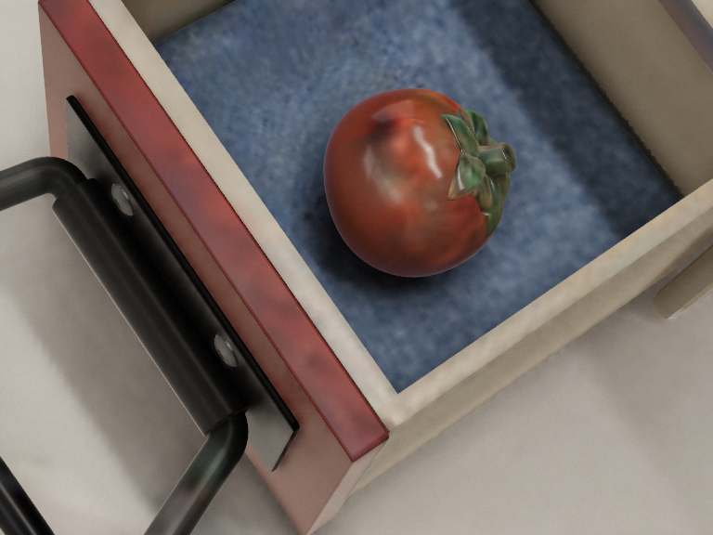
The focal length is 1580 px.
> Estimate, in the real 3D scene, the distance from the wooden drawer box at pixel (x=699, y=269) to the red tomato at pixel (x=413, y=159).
9.3 centimetres
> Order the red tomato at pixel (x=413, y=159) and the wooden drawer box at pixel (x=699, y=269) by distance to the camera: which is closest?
The red tomato
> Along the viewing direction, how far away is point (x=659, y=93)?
36.9 centimetres
